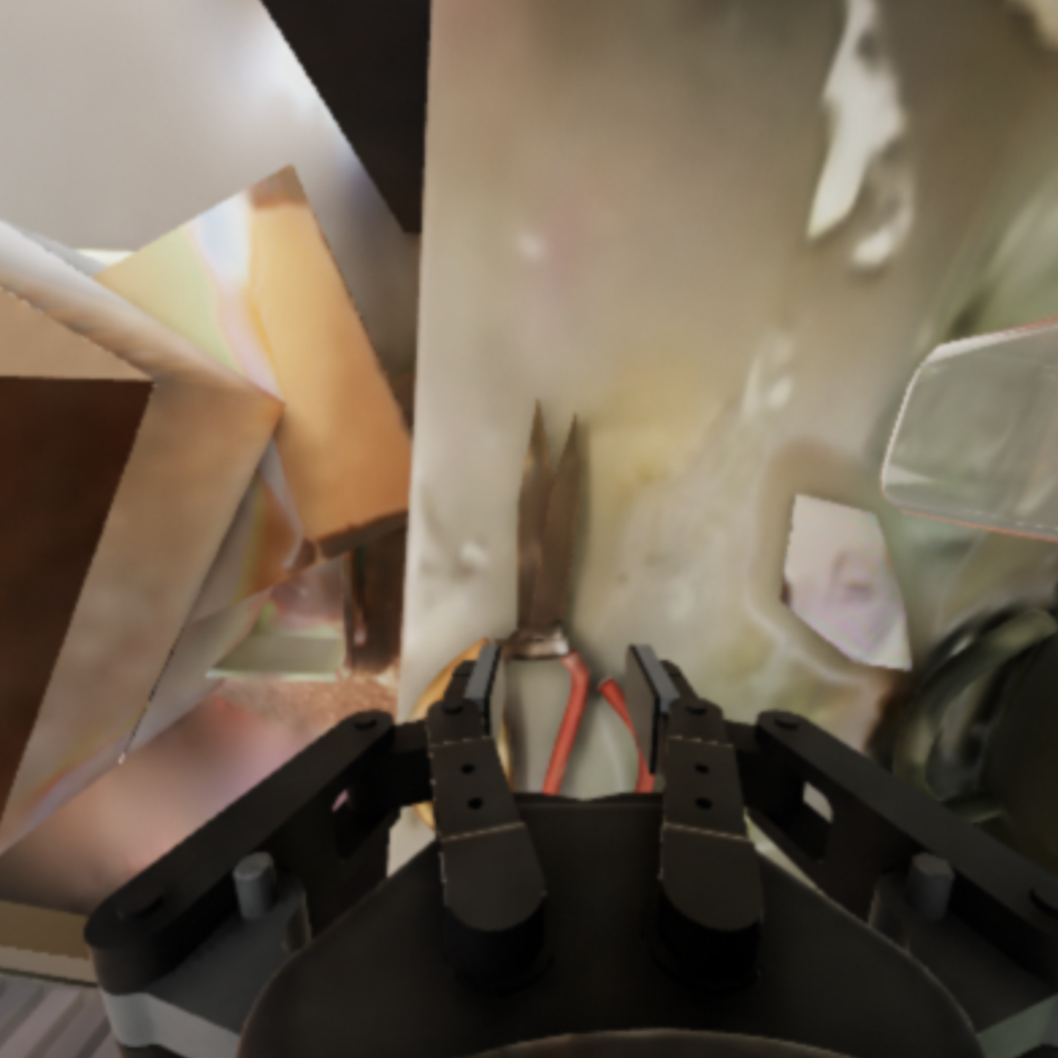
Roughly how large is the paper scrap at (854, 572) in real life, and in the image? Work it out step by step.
Actual span ≈ 6.0 cm
Edges: (842, 651), (864, 511)
Span in the image = √((864 - 842)² + (651 - 511)²) = 142 px
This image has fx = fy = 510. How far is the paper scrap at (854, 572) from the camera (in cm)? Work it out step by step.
Distance = focal length · actual span / span in the image = 510 · 6.0 / 142 = 21.5 cm
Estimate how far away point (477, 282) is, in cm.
18.8
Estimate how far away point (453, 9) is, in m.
0.17
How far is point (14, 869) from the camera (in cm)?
107.9
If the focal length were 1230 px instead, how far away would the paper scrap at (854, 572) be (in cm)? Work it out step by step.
Distance = focal length · actual span / span in the image = 1230 · 6.0 / 142 = 52.0 cm
